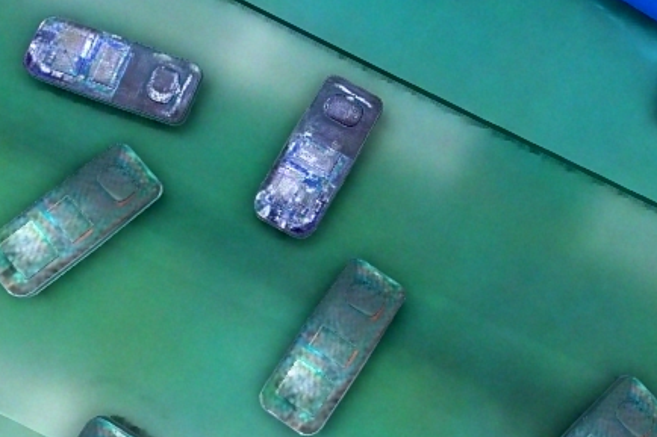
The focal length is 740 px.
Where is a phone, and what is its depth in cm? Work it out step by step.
Pixel: (91, 70)
Edges: (31, 40), (195, 99)
Size in pixels = √((195 - 31)² + (99 - 40)²) = 174 px
Actual size ≈ 11.8 cm
Distance = focal length · actual size / size in pixels = 740 · 11.8 / 174 = 50.2 cm
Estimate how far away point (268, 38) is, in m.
0.535
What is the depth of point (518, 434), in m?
0.498
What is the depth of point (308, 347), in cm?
48.2
